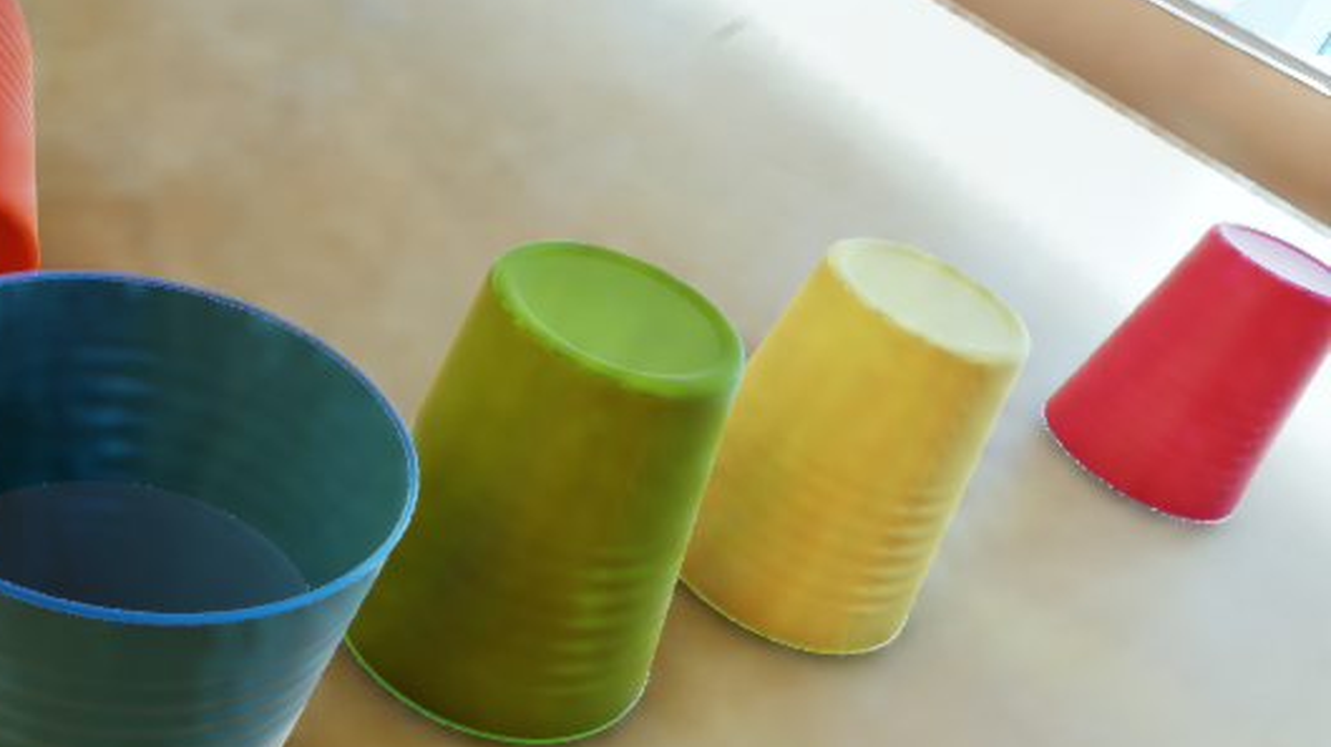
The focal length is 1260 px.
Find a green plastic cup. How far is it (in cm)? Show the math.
Position in the image: (459, 612)
Edge pixels: (470, 734), (622, 251)
Size in the image = sqrt((622 - 470)^2 + (734 - 251)^2) = 506 px
Real size ≈ 10.3 cm
Distance from the camera = focal length * real size / size in the image = 1260 * 10.3 / 506 = 25.6 cm
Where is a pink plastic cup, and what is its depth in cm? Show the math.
Position in the image: (1176, 368)
Edge pixels: (1119, 490), (1273, 236)
Size in the image = sqrt((1273 - 1119)^2 + (490 - 236)^2) = 297 px
Real size ≈ 9.9 cm
Distance from the camera = focal length * real size / size in the image = 1260 * 9.9 / 297 = 42.0 cm
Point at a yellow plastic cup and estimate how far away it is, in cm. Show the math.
Position in the image: (856, 521)
Edge pixels: (761, 633), (934, 256)
Size in the image = sqrt((934 - 761)^2 + (633 - 256)^2) = 415 px
Real size ≈ 10.2 cm
Distance from the camera = focal length * real size / size in the image = 1260 * 10.2 / 415 = 31.0 cm
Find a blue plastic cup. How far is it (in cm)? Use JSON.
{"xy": [104, 494], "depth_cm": 21.4}
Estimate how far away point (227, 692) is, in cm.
16.3
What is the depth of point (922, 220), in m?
0.60
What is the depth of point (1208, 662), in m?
0.38
